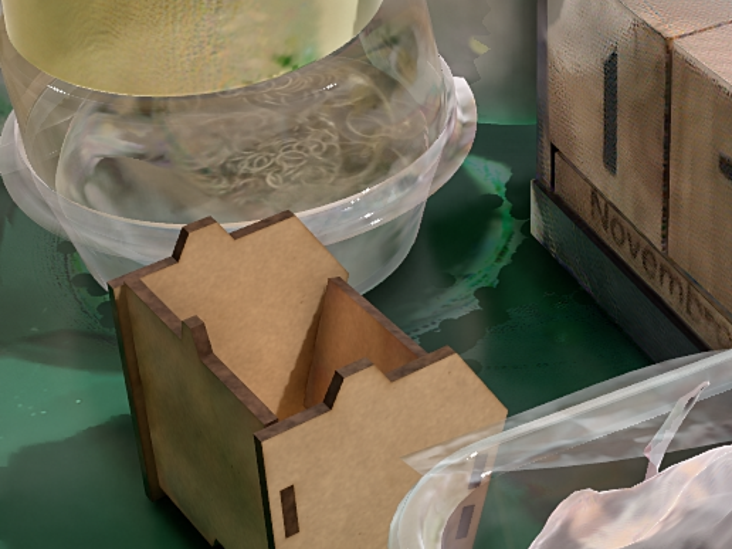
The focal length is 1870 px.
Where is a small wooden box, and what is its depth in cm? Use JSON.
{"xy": [308, 509], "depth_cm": 33.6}
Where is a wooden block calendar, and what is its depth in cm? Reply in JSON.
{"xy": [579, 250], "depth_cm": 44.1}
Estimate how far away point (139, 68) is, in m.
0.386
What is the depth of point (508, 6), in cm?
43.8
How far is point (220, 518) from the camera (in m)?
0.364
